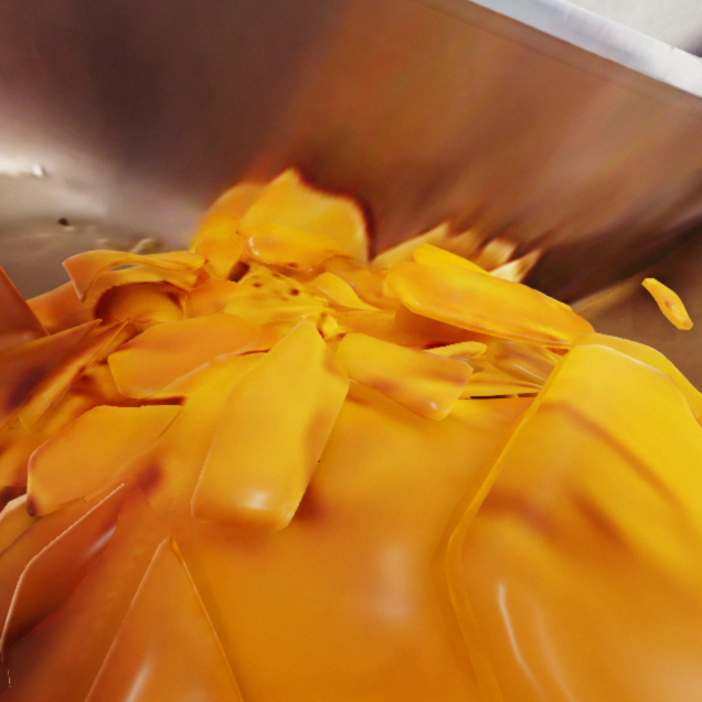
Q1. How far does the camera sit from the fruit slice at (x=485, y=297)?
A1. About 116mm

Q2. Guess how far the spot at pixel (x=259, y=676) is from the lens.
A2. About 29mm

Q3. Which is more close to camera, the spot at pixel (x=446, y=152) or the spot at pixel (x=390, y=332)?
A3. The spot at pixel (x=390, y=332)

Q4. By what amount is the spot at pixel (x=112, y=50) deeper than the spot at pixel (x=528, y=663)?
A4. About 136mm

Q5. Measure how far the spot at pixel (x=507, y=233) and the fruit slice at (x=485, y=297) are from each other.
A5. About 96mm

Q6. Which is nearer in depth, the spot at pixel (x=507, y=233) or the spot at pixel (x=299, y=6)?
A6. The spot at pixel (x=299, y=6)

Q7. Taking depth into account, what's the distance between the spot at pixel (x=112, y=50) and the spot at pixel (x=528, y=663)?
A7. About 268mm

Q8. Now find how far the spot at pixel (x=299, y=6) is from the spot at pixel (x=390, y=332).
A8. About 154mm

